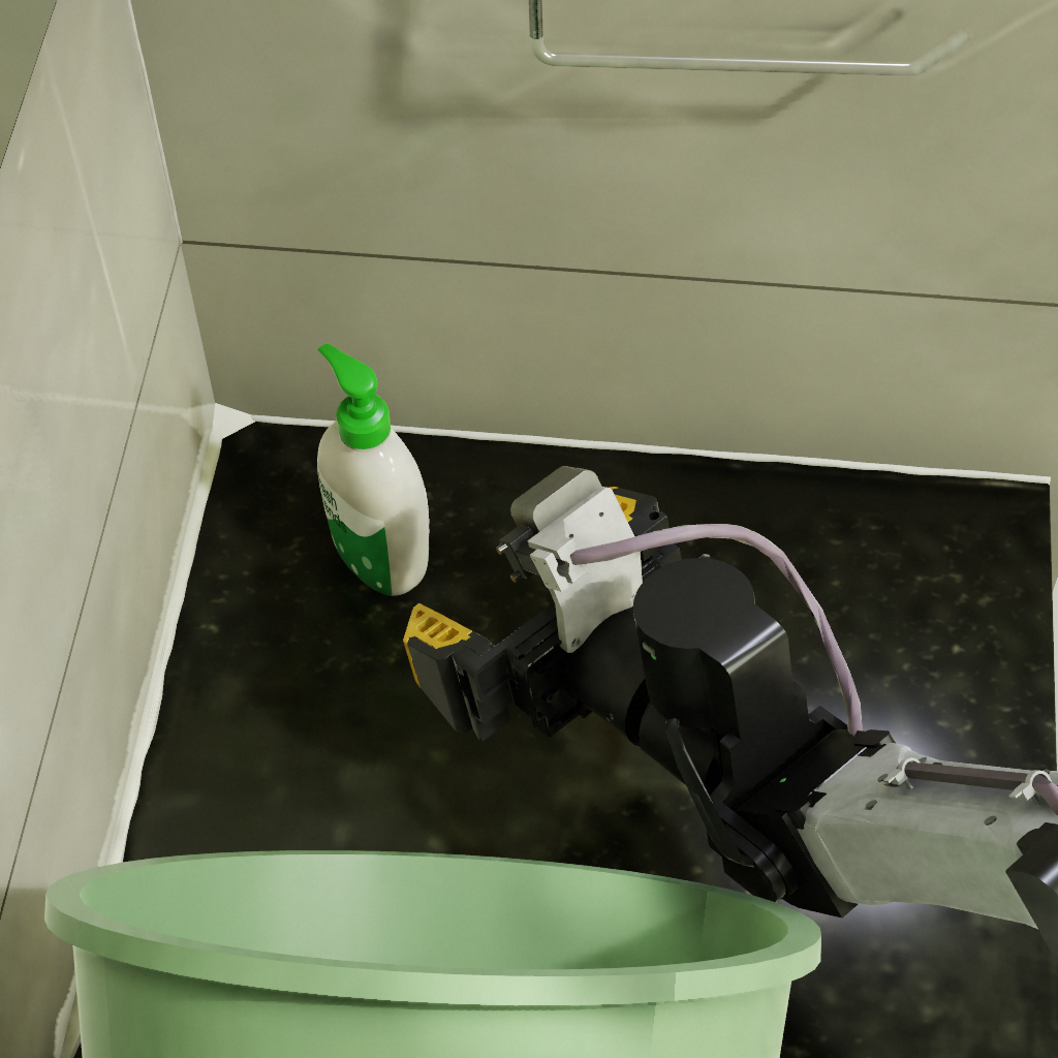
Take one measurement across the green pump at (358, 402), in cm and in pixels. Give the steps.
True size ≈ 5.4 cm
Edge pixels: (346, 354), (370, 448)
Size in pixels = √((370 − 346)² + (448 − 354)²) = 97 px
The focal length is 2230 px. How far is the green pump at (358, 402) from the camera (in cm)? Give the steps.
Depth = focal length × true size / size in pixels = 2230 × 5.4 / 97 = 124.1 cm
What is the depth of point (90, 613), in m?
1.148
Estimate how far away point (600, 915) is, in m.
1.020
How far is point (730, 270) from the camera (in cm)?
124.1
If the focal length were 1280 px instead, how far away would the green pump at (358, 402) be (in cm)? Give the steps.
Depth = focal length × true size / size in pixels = 1280 × 5.4 / 97 = 71.3 cm
